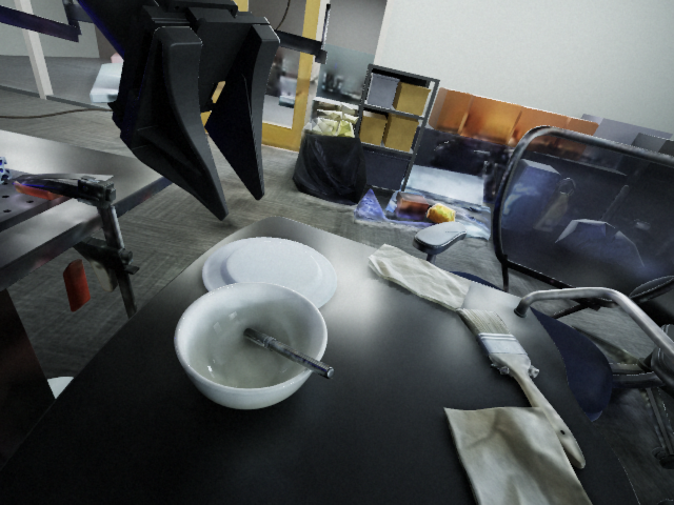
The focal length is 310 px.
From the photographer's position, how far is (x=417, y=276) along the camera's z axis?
524mm

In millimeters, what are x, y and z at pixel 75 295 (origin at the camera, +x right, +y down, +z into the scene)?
(-353, 58, 423)

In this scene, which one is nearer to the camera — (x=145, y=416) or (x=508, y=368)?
(x=145, y=416)

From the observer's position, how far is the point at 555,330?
2.671 feet

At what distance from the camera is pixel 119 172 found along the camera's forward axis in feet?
1.523

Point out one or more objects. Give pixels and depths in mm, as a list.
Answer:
- paint brush (497, 332): 426 mm
- dark rod (326, 370): 235 mm
- wrinkled paper (412, 276): 521 mm

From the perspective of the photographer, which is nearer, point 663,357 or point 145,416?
point 145,416

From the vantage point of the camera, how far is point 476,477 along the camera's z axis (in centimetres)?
26.8

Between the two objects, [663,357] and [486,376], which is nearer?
[486,376]

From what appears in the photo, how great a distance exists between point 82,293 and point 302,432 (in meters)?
0.368

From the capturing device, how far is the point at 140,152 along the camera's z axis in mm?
225

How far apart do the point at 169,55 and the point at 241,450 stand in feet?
0.919

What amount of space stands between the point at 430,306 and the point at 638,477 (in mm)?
1248

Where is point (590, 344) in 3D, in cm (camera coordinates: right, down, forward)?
(63.5, 23.1, 78.7)

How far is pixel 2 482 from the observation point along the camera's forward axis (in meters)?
0.212

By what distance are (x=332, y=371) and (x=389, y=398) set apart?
0.121 m

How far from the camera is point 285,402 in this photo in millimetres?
299

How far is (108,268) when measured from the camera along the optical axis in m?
0.405
